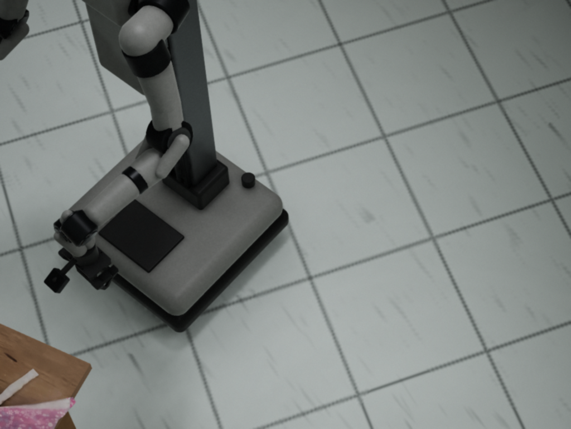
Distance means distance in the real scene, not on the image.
how far between point (455, 217) and point (454, 346)
Reply in plain English. Answer: Between point (455, 217) and point (454, 346), the distance is 0.43 metres.
how far between point (57, 360) and point (10, 273)
Reply in plain English. Answer: Between point (57, 360) and point (10, 273), the distance is 1.06 metres.
how far between point (69, 187) and point (569, 338)
Reply in plain English. Answer: Between point (69, 187) and point (569, 338), the distance is 1.57 metres.
I want to know how far point (109, 24) is from the camera. Reply in plain English. Answer: In camera coordinates, point (109, 24) has a depth of 2.74 metres.
Along the viewing direction, how far away is point (454, 346)? Reply in plain English. Answer: The depth at point (454, 346) is 3.51 metres.
Point (569, 338) is how far from the camera? Reply in plain English. Answer: Point (569, 338) appears at a camera distance of 3.52 metres.
Depth check: which is nearer the camera, point (57, 360) or point (69, 187)? Reply in plain English. Answer: The nearer to the camera, of point (57, 360) and point (69, 187), is point (57, 360).
what depth is point (10, 273) at
Reply in plain English. Answer: Relative to the camera, point (10, 273) sits at a depth of 3.66 metres.
